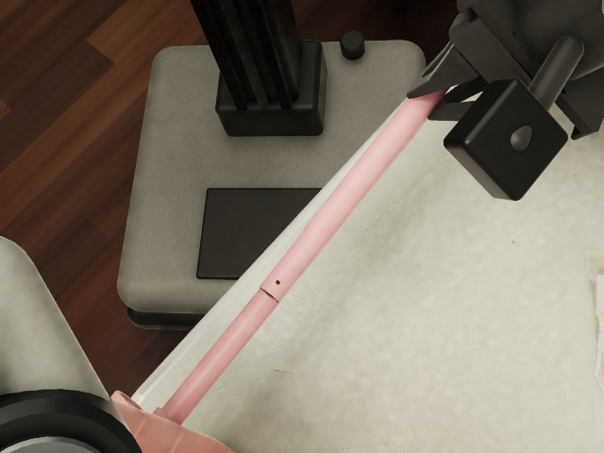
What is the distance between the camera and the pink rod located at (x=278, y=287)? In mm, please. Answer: 464 millimetres
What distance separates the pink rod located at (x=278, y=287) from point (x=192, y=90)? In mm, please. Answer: 937 millimetres
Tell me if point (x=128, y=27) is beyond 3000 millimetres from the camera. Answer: no
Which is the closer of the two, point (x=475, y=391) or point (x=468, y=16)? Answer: point (x=468, y=16)
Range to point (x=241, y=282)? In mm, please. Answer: 675 millimetres
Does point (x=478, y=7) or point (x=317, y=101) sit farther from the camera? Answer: point (x=317, y=101)
